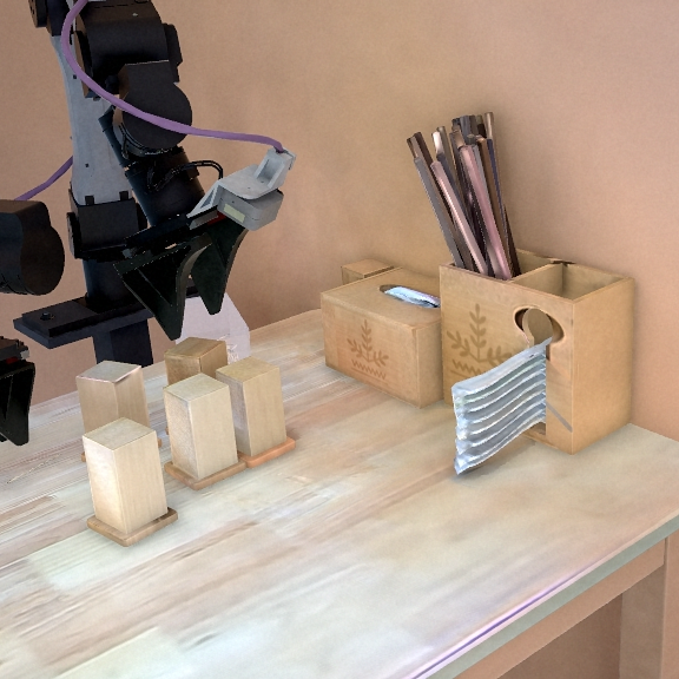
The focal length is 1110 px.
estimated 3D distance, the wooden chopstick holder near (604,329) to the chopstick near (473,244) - 6 in.
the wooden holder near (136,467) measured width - 2 in.
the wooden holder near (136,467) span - 4 in.
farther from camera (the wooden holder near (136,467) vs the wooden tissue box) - The wooden tissue box.
